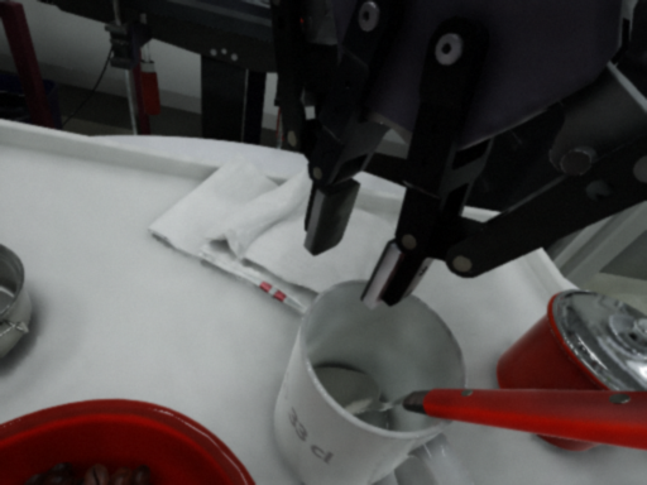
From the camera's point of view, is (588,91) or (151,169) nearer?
(588,91)

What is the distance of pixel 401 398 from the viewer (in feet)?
0.544

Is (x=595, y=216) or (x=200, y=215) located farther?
(x=200, y=215)

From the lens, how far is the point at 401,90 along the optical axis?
0.099 m

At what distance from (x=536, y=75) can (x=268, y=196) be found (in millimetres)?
288

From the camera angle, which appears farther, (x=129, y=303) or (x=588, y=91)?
(x=129, y=303)

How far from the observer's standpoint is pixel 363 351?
0.231 meters

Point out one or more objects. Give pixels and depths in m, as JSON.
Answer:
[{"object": "red handled utensil", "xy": [602, 414], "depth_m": 0.093}]

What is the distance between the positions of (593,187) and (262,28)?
0.446 metres

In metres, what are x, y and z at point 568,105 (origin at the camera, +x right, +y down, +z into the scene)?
(0.056, -0.031, 0.077)

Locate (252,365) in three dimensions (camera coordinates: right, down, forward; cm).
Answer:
(-5.1, 8.8, 23.9)

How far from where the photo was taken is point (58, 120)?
1.265 m

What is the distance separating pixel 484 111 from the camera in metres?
0.085

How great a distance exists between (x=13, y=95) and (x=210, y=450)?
1.460 m

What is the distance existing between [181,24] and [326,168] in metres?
0.482

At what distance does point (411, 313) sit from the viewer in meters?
0.192

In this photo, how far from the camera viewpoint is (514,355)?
256mm

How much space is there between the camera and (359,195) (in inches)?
15.84
